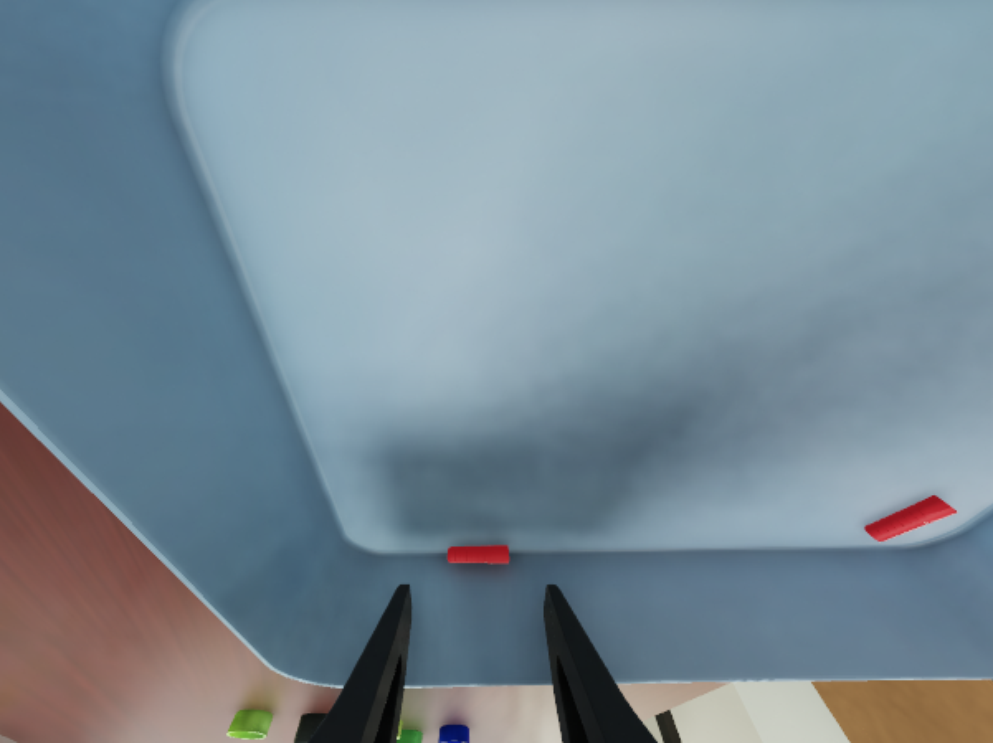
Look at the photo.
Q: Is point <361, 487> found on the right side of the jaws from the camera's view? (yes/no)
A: No.
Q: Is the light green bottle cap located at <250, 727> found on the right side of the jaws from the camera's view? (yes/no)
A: No.
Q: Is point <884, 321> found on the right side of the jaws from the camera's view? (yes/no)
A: Yes.
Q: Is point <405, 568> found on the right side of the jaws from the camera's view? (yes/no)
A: No.
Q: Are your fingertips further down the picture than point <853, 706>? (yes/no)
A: No.
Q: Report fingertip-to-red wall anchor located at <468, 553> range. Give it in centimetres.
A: 3.1
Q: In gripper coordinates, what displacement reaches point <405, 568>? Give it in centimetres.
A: left: 2.9, down: 2.4, forward: 2.5
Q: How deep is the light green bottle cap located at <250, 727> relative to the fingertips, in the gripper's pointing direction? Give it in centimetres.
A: 7.0
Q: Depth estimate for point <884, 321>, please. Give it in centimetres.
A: 7.9
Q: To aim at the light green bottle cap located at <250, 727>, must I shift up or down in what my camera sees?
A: down
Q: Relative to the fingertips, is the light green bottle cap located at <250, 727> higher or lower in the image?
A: Lower.
